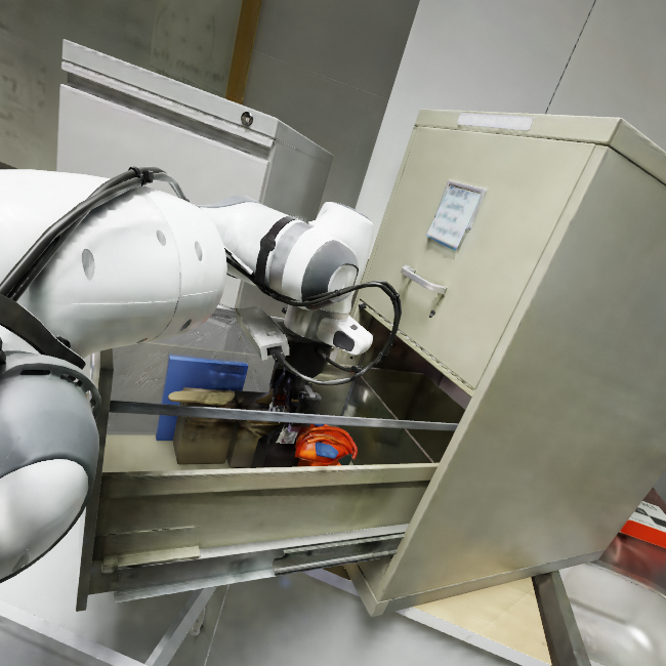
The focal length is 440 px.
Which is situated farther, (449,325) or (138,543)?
(449,325)

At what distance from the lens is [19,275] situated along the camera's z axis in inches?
8.37

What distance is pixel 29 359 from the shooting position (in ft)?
0.697

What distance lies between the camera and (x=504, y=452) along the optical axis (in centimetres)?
63.6

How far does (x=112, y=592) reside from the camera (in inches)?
29.41

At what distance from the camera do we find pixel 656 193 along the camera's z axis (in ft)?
1.742

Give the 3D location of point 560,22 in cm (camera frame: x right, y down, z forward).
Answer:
(52.7, -69.7, 108.3)

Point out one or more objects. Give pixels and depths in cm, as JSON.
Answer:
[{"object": "beige file cabinet", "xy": [573, 404], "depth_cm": 65.6}, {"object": "paper note", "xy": [441, 229], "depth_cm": 67.3}]

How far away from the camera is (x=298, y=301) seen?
1.728 ft

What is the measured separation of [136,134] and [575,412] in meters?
0.873

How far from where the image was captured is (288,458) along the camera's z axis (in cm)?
70.1

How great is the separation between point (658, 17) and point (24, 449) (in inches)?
55.83

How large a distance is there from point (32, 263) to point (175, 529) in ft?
1.217

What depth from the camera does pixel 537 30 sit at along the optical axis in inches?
43.19

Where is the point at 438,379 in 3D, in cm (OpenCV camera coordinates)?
(26.1, 12.3, 105.9)

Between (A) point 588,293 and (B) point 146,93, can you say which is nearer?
(A) point 588,293

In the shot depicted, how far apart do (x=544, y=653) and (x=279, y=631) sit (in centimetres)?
52.2

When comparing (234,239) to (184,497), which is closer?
(184,497)
